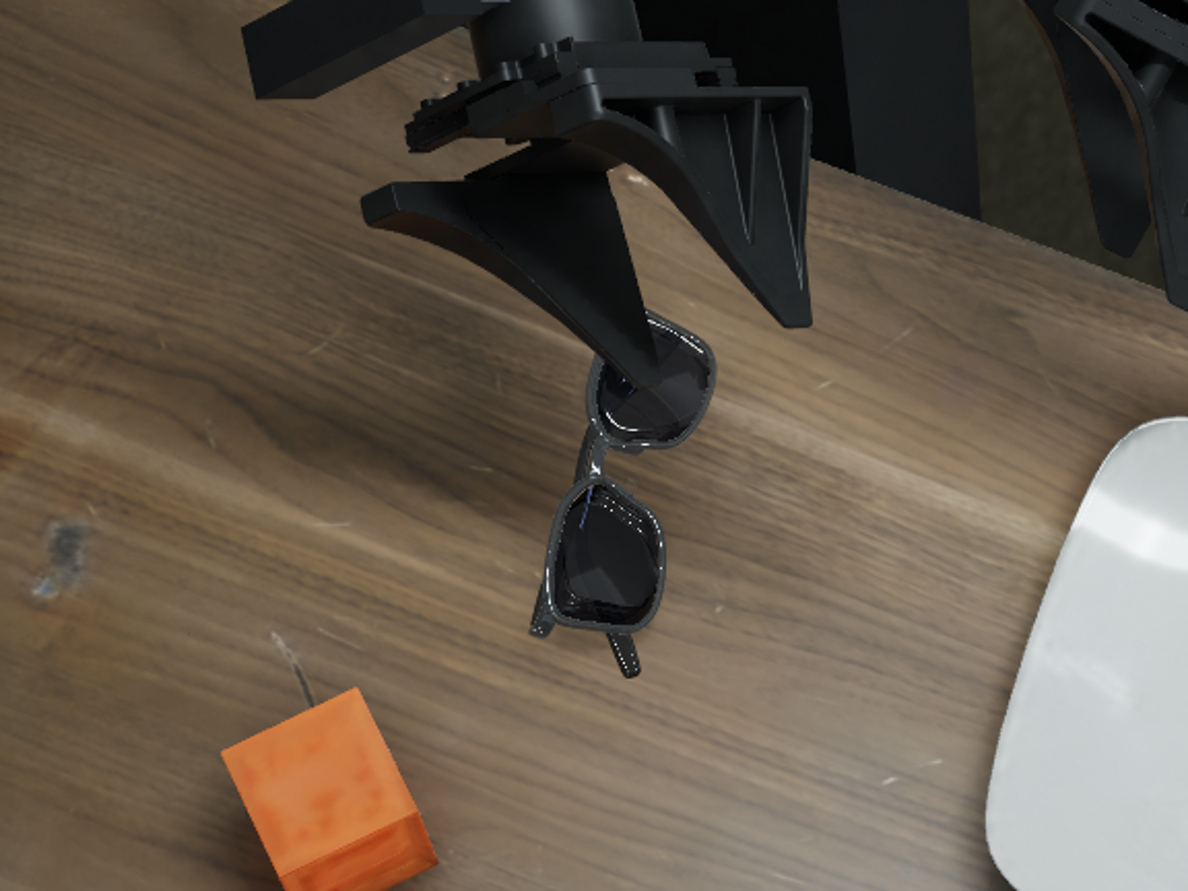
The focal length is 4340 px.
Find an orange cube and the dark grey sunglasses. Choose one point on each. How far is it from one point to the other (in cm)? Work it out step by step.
Orange cube: pixel (312, 799), depth ≈ 153.2 cm
Dark grey sunglasses: pixel (613, 568), depth ≈ 159.7 cm
Offset in the image plane ≈ 13.1 cm
Depth offset = 159.7 - 153.2 = 6.5 cm
Total distance = √(offset in the image plane² + depth offset²) = √(13.1² + 6.5²) = 14.6 cm
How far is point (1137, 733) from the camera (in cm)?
157.3
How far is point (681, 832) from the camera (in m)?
1.58
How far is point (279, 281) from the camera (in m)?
1.69
